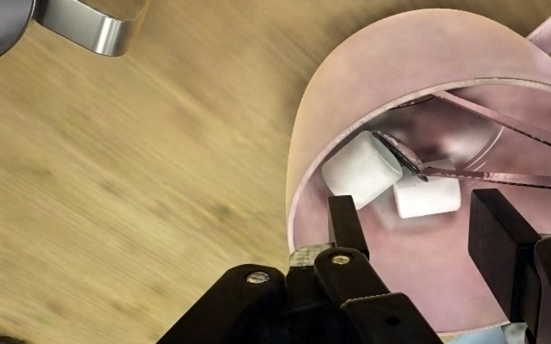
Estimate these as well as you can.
| the white marshmallow at [363, 162] observed depth | 263mm |
| the spot at [374, 137] distance to camera | 275mm |
| the spot at [413, 186] depth | 276mm |
| sensor-to-spot at [127, 22] distance | 177mm |
| Distance (the spot at [499, 267], the white marshmallow at [363, 162]) | 123mm |
